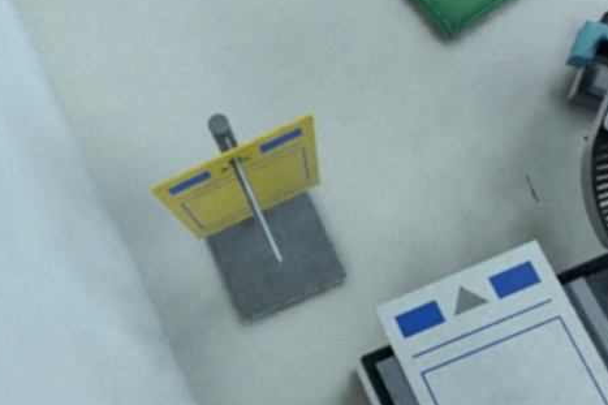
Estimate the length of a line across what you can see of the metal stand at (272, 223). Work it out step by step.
Physical size ≈ 9.0 cm
Edge pixels: (214, 249), (314, 206)
Size in pixels = √((314 − 214)² + (249 − 206)²) = 109 px
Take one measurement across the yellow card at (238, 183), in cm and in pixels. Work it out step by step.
Physical size ≈ 10.0 cm
Edge pixels: (173, 214), (316, 147)
Size in pixels = √((316 − 173)² + (214 − 147)²) = 158 px
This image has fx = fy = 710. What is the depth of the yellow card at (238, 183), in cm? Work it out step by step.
Depth = focal length × physical size / size in pixels = 710 × 10.0 / 158 = 44.9 cm
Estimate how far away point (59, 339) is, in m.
0.33
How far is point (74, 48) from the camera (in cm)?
66.9
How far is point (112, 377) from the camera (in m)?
0.38
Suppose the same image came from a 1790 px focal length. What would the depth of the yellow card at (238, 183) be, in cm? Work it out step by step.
Depth = focal length × physical size / size in pixels = 1790 × 10.0 / 158 = 113.3 cm
